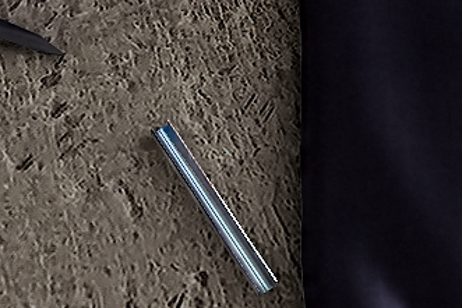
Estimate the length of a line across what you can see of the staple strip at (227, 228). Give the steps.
Real span ≈ 12.0 cm
Opposite edges: (160, 128), (268, 289)
Span in pixels = √((268 - 160)² + (289 - 128)²) = 194 px
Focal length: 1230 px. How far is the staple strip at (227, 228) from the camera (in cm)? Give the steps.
Distance from the camera = focal length · real span / span in pixels = 1230 · 12.0 / 194 = 76.1 cm
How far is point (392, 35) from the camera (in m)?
0.763
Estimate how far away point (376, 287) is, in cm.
68.7
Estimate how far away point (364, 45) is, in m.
0.759
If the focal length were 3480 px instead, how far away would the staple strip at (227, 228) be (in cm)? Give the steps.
Distance from the camera = focal length · real span / span in pixels = 3480 · 12.0 / 194 = 215.3 cm
